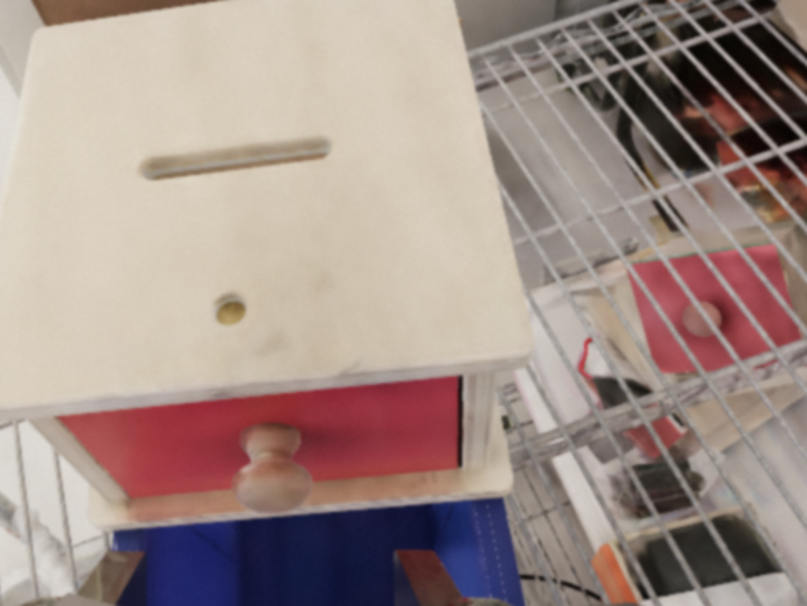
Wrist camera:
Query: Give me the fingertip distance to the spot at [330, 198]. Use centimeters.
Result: Around 11.4 centimetres, I'd say.
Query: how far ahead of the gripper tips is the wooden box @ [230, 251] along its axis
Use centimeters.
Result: 6.5 centimetres forward.
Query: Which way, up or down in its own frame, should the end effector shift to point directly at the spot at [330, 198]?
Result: To aim directly at the spot at [330, 198], the end effector must shift, in its own frame, up.
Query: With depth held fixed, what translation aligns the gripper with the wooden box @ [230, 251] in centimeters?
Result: That's 1.2 centimetres to the left and 7.4 centimetres up.
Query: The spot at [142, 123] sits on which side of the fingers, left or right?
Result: From what I can see, left.
